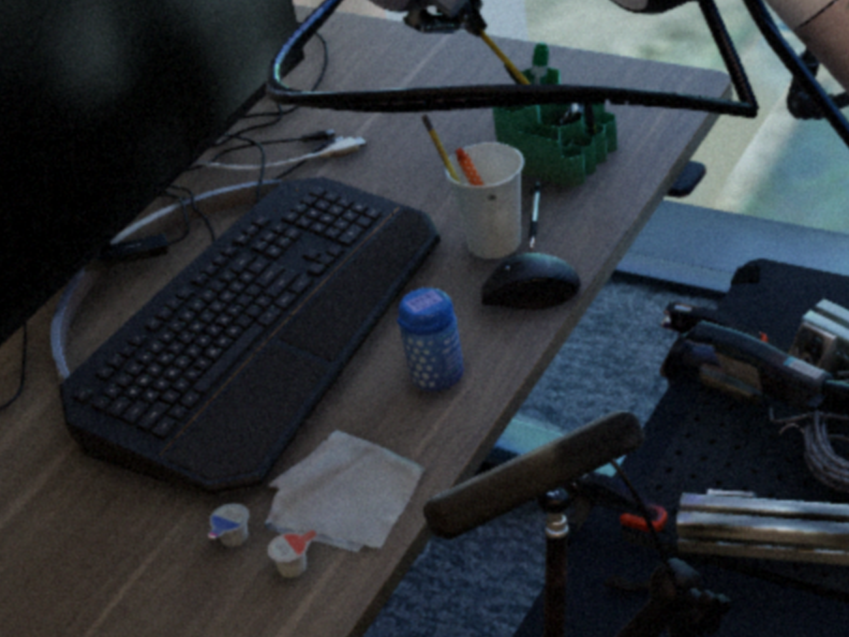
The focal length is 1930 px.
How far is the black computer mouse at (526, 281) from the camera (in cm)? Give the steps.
True size ≈ 10.3 cm
Endpoints: (485, 281), (580, 281)
Size in the image = 580 - 485 = 95 px
Depth = focal length × true size / size in the image = 1930 × 10.3 / 95 = 209.3 cm
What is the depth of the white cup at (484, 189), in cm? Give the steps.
True size ≈ 13.0 cm
Endpoints: (484, 142), (484, 258)
Size in the image = 258 - 142 = 116 px
Depth = focal length × true size / size in the image = 1930 × 13.0 / 116 = 216.3 cm
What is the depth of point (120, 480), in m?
1.94
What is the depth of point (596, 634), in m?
1.69
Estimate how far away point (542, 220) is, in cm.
220.9
